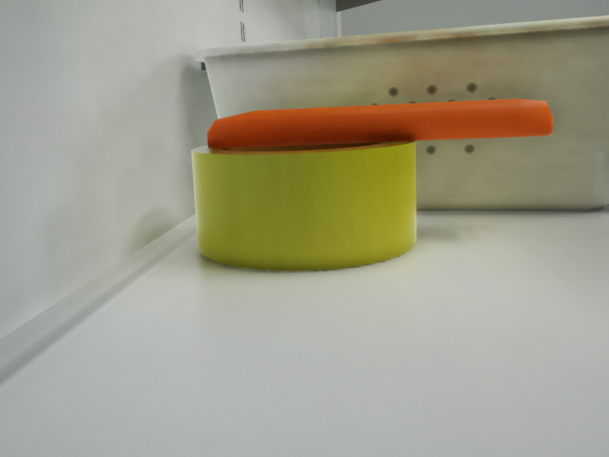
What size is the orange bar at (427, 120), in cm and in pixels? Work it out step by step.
Real size: about 14.6 cm
Edge pixels: (208, 129), (552, 116)
Apparent size = sqrt((552 - 208)^2 + (129 - 116)^2) = 344 px
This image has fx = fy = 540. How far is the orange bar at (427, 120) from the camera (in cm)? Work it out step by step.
Depth = focal length * real size / apparent size = 540 * 14.6 / 344 = 22.9 cm
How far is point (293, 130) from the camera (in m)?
0.238
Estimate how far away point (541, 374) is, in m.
0.122
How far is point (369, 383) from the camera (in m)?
0.121
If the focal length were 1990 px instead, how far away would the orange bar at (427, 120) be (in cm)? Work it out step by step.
Depth = focal length * real size / apparent size = 1990 * 14.6 / 344 = 84.5 cm
